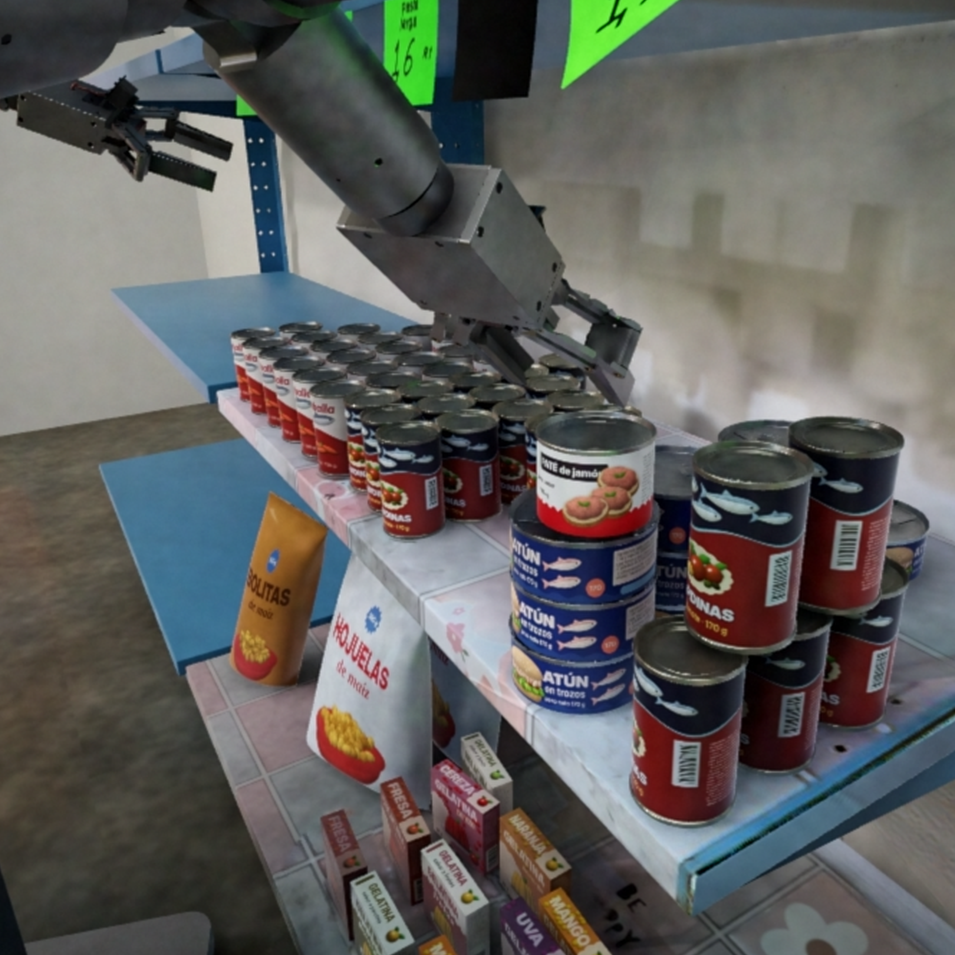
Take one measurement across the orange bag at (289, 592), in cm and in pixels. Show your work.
Physical size ≈ 8.8 cm
Endpoints: (245, 583), (315, 598)
Apparent size = √((315 - 245)² + (598 - 583)²) = 72 px
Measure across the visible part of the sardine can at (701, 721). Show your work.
Physical size ≈ 5.1 cm
Endpoints: (633, 720), (740, 722)
Apparent size = √((740 - 633)² + (722 - 720)²) = 107 px
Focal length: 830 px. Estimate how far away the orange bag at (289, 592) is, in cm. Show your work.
Depth = focal length · physical size / apparent size = 830 · 8.8 / 72 = 101.4 cm
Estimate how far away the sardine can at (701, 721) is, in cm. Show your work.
Depth = focal length · physical size / apparent size = 830 · 5.1 / 107 = 39.6 cm
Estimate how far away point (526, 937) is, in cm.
71.1
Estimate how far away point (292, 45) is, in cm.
28.6
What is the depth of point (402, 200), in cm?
35.5
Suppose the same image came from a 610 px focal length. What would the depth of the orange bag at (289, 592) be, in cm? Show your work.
Depth = focal length · physical size / apparent size = 610 · 8.8 / 72 = 74.6 cm
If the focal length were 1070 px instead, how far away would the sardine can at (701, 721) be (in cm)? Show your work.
Depth = focal length · physical size / apparent size = 1070 · 5.1 / 107 = 51.0 cm
